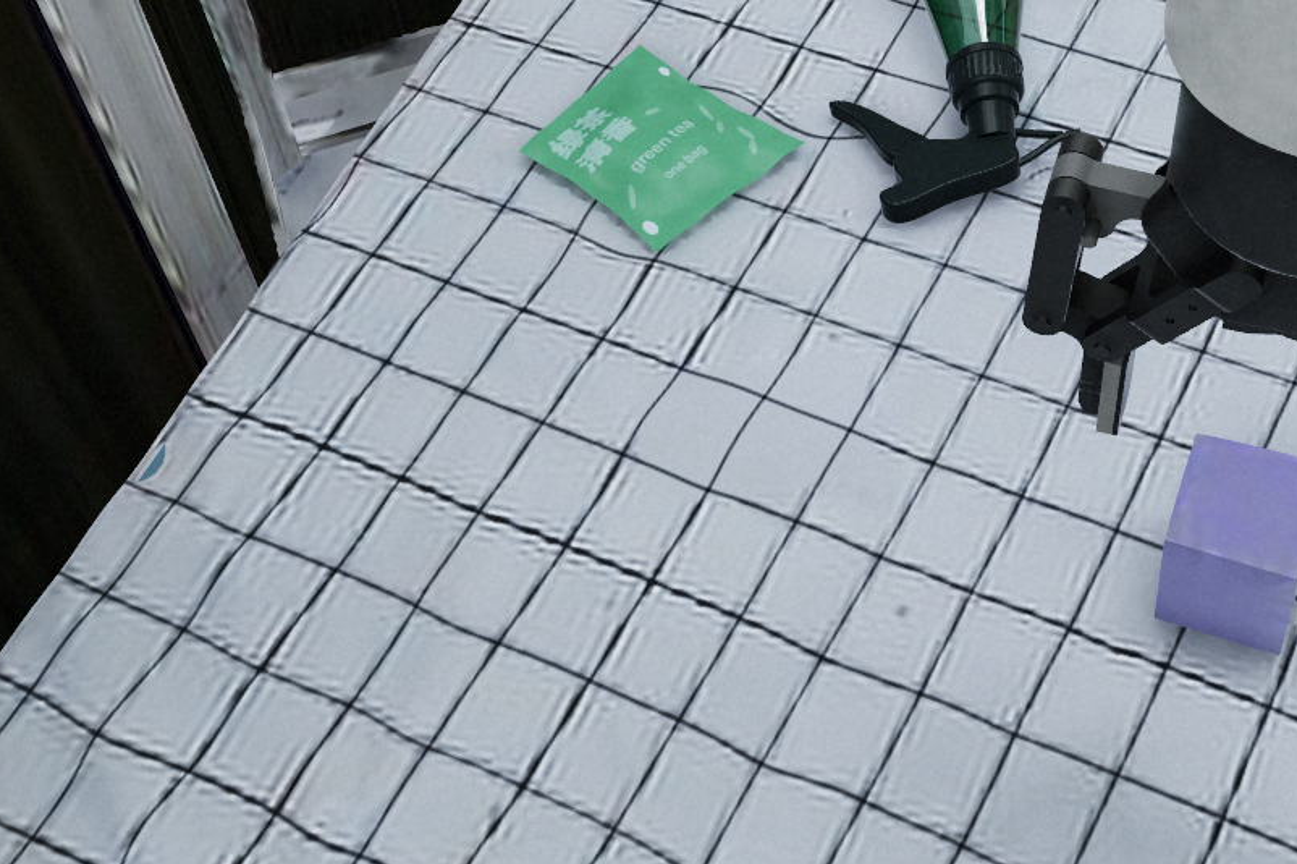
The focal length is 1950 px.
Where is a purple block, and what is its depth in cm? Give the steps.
Location: (1270, 520)
Edges: (1211, 635), (1262, 448)
Size in pixels = sqrt((1262 - 1211)^2 + (635 - 448)^2) = 194 px
Physical size ≈ 7.3 cm
Distance from the camera = focal length * physical size / size in pixels = 1950 * 7.3 / 194 = 73.4 cm
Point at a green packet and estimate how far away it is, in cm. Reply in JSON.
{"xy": [694, 144], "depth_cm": 88.3}
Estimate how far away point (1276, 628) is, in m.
0.71
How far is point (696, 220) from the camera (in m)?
0.86
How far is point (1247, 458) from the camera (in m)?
0.71
